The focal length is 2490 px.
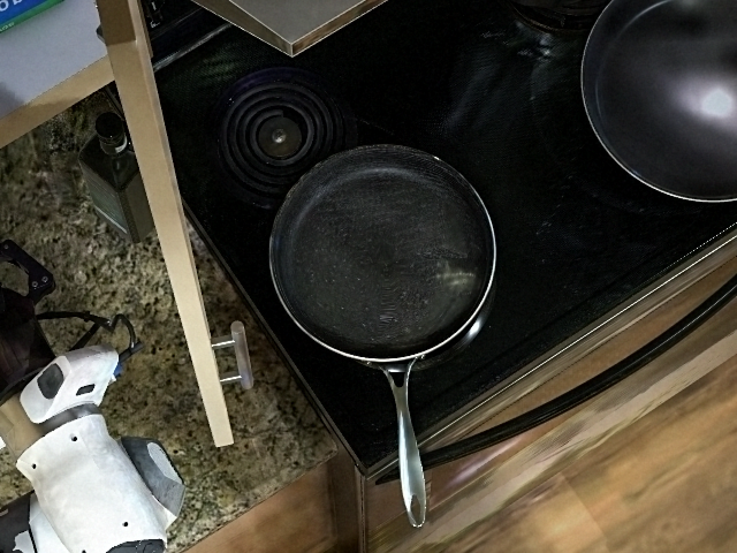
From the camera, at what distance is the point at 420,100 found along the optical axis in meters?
3.115

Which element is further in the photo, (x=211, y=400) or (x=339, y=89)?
(x=339, y=89)

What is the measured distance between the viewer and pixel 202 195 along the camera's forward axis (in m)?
3.081

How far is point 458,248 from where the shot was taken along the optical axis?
304.6 centimetres

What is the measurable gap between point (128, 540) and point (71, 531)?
50 millimetres

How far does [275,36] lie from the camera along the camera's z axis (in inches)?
90.09

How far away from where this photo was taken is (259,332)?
10.114 ft

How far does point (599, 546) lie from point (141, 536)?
1.894m

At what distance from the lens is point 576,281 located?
10.001 feet

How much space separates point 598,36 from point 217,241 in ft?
1.761

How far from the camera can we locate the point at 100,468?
2145 mm

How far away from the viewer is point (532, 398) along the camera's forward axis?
3206 mm

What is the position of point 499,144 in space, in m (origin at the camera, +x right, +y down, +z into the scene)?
(0.163, -0.164, 3.099)

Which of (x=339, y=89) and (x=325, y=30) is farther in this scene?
(x=339, y=89)

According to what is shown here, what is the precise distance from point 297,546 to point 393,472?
0.641 metres

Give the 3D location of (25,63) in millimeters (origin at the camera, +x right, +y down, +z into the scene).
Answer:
(-342, -212, 2485)

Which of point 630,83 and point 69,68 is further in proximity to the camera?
point 630,83

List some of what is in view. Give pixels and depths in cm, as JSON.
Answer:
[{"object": "black frying pan", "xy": [356, 232], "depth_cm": 305.2}, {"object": "cupboard door", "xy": [145, 119], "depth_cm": 156.5}]
